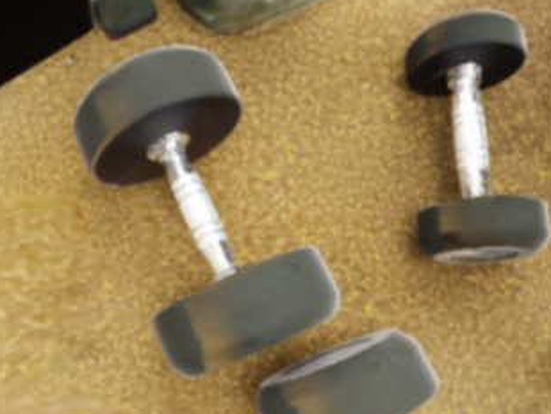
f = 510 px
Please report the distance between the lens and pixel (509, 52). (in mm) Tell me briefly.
Pixel (509, 52) lies at roughly 582 millimeters from the camera.
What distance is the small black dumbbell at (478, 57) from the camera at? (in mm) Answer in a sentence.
The photo places the small black dumbbell at (478, 57) at a depth of 588 millimeters.
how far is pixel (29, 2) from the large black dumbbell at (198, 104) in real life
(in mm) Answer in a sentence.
A string stretched from the large black dumbbell at (198, 104) to pixel (29, 2) would measure 226 millimeters.
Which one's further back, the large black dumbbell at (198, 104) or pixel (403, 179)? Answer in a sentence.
Checking the large black dumbbell at (198, 104) against pixel (403, 179), the farther from the camera turns out to be pixel (403, 179).
